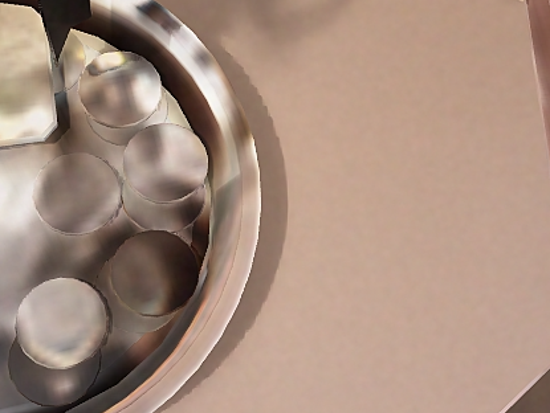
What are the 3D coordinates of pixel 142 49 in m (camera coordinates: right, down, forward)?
(-0.041, -0.048, 0.280)

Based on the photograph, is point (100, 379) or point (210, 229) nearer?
point (100, 379)

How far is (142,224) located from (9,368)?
53 mm

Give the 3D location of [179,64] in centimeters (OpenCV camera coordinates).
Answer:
(-2.9, -4.3, 27.3)

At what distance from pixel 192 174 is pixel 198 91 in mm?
25

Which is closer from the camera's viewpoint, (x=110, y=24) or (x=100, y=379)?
(x=100, y=379)

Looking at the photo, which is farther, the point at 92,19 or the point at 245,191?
the point at 92,19

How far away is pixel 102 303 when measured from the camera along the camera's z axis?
25.5 centimetres

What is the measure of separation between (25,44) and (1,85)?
1.4 centimetres

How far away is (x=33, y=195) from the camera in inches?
10.27

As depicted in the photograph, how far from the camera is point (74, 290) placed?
0.255 metres

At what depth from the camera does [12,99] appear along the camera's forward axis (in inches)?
10.28

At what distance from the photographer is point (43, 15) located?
0.214m

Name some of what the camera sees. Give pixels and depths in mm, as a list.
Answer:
- coin [76,193]: 262 mm

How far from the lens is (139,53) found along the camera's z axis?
0.925ft

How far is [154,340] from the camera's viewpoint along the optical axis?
0.258m

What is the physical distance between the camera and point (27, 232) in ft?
0.856

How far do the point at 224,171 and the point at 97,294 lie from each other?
51mm
